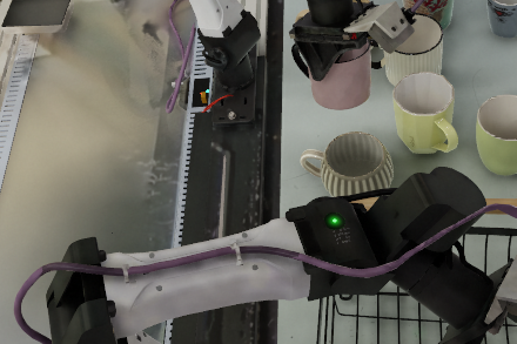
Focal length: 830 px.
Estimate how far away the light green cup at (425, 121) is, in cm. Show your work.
Physical size ≈ 12.5 cm
Edge pixels: (421, 71), (428, 153)
Size in pixels = √((428 - 421)² + (153 - 71)²) = 82 px
Distance = focal length · physical size / size in pixels = 830 · 12.5 / 82 = 126.5 cm
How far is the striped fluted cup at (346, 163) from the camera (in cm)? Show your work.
Physical size ≈ 12.6 cm
Edge pixels: (309, 171), (389, 155)
Size in pixels = √((389 - 309)² + (171 - 155)²) = 82 px
Distance = focal length · physical size / size in pixels = 830 · 12.6 / 82 = 127.5 cm
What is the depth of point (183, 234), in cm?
128.1
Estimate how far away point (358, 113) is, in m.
1.34
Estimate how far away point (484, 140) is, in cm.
115.6
